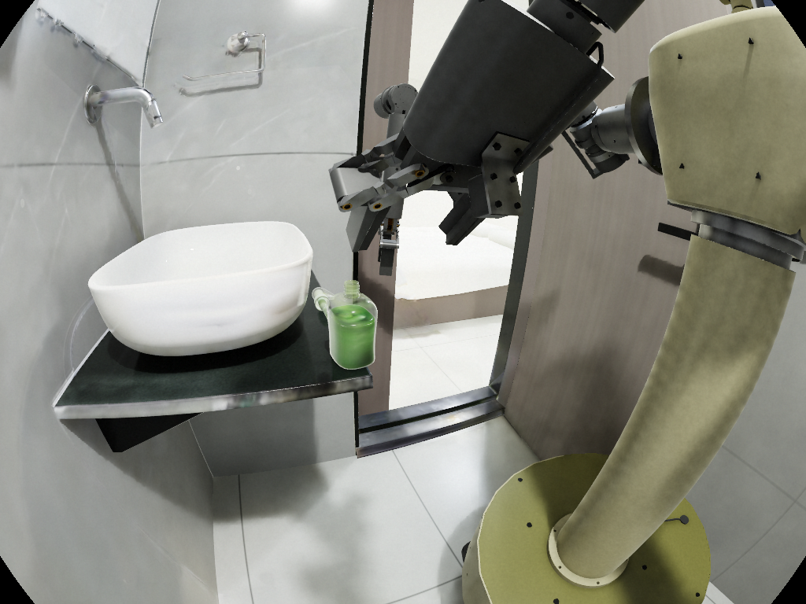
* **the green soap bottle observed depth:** 40 cm
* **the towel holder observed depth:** 54 cm
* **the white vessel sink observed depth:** 61 cm
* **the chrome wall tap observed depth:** 33 cm
